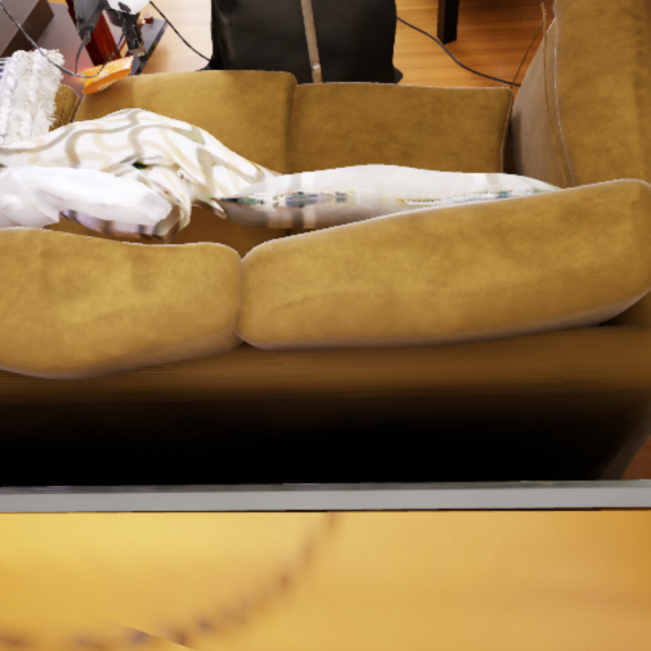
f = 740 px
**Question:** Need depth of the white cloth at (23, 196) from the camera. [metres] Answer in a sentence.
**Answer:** The white cloth at (23, 196) sits 1.33 m from the camera.

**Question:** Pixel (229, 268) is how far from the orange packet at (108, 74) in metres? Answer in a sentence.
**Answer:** The orange packet at (108, 74) and pixel (229, 268) sit about 0.93 m from each other.

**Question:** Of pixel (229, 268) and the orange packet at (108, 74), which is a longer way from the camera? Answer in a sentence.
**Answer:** Looking at pixel (229, 268) and the orange packet at (108, 74), the one further back is the orange packet at (108, 74).

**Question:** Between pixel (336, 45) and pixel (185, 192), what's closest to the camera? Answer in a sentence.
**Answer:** Between pixel (336, 45) and pixel (185, 192), the one more in the foreground is pixel (185, 192).

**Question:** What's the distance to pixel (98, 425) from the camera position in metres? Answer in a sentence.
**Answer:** The z-distance from the camera to pixel (98, 425) is 1.39 m.

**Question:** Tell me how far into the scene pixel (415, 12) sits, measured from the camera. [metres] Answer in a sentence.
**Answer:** Relative to the camera, pixel (415, 12) sits at a depth of 2.61 m.

